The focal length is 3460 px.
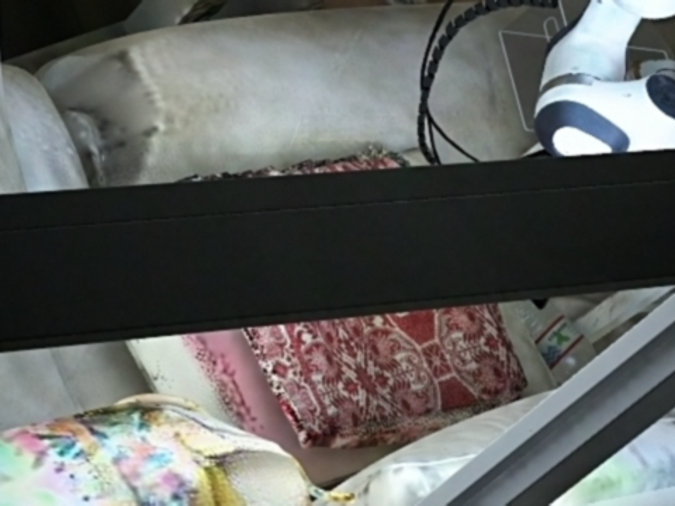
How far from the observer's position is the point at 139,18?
4.558 m

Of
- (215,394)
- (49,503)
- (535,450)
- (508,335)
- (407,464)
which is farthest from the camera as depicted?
(508,335)

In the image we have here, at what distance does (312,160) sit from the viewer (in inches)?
166.22

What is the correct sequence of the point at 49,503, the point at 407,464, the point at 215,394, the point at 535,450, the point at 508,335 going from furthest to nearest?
the point at 508,335, the point at 215,394, the point at 407,464, the point at 49,503, the point at 535,450

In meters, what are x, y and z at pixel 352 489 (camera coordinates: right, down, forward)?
(0.015, 0.247, 3.611)

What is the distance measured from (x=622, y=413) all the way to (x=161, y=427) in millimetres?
1154

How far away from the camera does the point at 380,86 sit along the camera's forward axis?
4292mm

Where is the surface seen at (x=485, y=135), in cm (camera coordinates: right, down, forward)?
(18.8, -14.9, 437.8)

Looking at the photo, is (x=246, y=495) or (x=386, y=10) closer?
(x=246, y=495)

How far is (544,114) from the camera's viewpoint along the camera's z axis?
3990 millimetres

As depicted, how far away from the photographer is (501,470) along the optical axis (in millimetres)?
2471

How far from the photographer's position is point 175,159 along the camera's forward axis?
411.2 cm

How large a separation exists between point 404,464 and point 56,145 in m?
0.717

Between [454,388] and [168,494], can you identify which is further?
[454,388]

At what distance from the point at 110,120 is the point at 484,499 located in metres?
1.705

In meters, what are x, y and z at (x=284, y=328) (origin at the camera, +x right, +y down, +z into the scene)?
(-0.060, 0.085, 3.911)

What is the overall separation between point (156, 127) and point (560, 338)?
57.0cm

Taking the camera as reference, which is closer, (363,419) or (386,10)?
(363,419)

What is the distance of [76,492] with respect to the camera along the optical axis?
3342 mm

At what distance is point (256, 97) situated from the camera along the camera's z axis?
13.699 ft

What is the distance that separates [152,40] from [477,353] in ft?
1.797

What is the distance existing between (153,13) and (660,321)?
230.2 cm

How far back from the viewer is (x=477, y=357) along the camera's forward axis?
4.099 m
